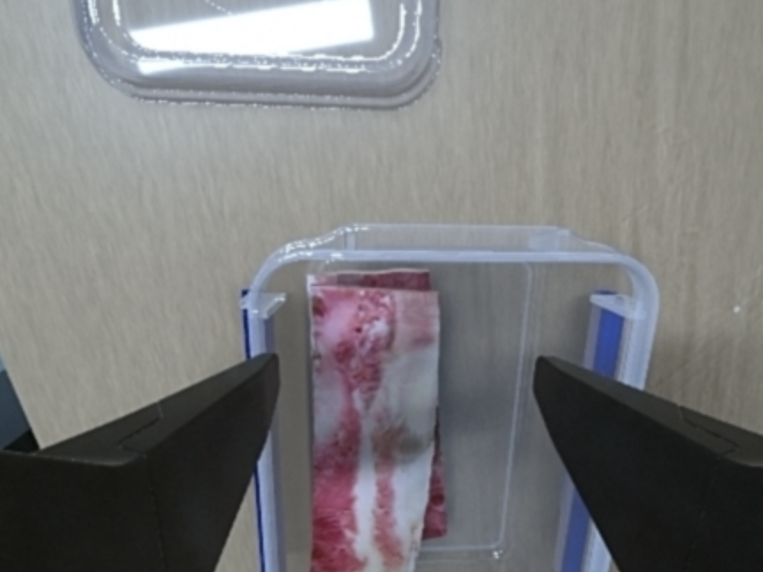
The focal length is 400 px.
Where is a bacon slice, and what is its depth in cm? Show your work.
Position in the image: (354, 348)
Edge pixels: (313, 434), (434, 434)
Apparent span = 434 - 313 = 121 px
Physical span ~ 5.6 cm
Depth = focal length * physical span / apparent span = 400 * 5.6 / 121 = 18.5 cm
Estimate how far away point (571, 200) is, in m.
0.191
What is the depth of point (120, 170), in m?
0.177
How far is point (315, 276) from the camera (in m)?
0.179
